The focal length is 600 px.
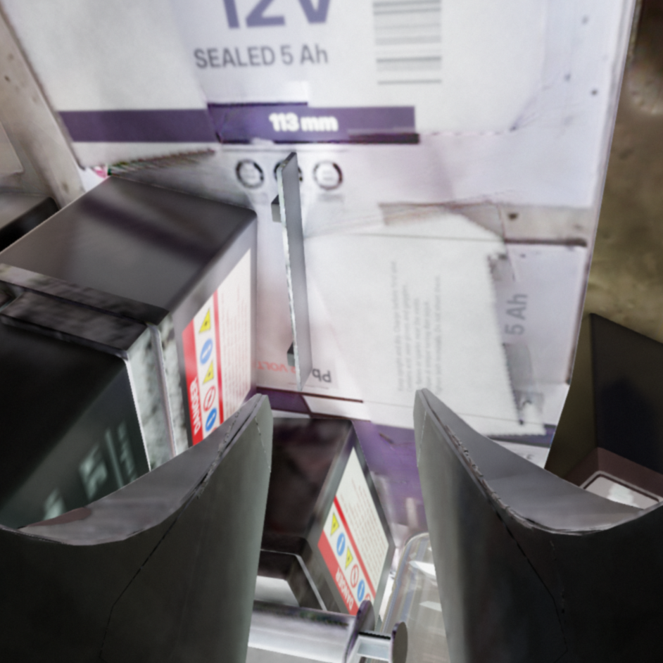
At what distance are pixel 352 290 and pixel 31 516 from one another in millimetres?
144

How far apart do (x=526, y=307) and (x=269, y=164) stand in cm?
11.3

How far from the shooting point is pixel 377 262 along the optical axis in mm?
237

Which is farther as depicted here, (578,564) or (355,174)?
(355,174)

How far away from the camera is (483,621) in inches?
3.40

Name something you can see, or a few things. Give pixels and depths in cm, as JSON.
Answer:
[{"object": "battery", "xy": [129, 302], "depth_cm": 18.7}, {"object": "dark grey strip", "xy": [288, 171], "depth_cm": 21.2}, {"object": "syringe", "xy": [298, 635], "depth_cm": 23.6}]

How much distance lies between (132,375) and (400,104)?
0.12 meters

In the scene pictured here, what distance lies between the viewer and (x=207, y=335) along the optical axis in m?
0.22

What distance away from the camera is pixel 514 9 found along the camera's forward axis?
0.556ft

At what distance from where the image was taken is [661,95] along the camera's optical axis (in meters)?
0.47

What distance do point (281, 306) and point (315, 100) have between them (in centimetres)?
9.5

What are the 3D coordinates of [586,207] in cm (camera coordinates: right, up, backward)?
(8.6, 4.2, -19.9)

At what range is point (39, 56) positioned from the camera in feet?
0.74

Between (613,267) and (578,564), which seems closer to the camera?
(578,564)

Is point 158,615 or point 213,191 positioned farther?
point 213,191

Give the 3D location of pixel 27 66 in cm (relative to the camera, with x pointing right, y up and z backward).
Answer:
(-11.7, 10.2, -22.9)

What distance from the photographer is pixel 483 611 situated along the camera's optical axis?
86mm

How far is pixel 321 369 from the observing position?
11.21 inches
